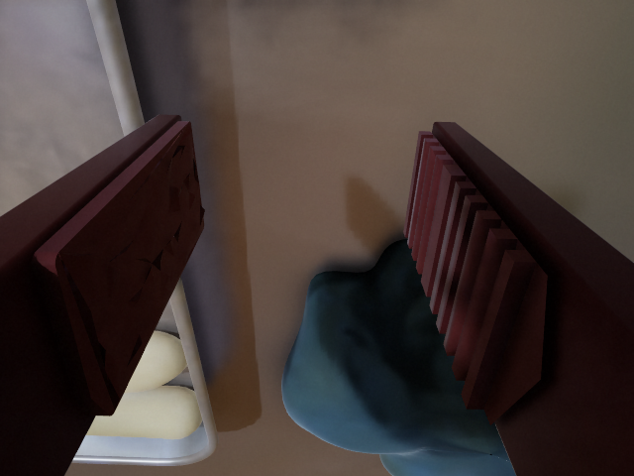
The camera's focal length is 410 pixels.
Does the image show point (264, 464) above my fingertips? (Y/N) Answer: N
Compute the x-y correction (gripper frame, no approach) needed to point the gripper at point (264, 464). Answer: Left by 4.4 cm; down by 32.0 cm
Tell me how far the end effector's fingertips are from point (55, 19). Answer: 9.8 cm
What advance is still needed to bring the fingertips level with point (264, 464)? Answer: 13.5 cm
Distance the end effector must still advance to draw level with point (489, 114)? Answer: 7.3 cm
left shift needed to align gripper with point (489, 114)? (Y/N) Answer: N
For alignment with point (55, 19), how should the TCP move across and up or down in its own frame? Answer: Left by 7.3 cm; up by 2.3 cm
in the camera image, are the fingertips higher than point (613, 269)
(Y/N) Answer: Y
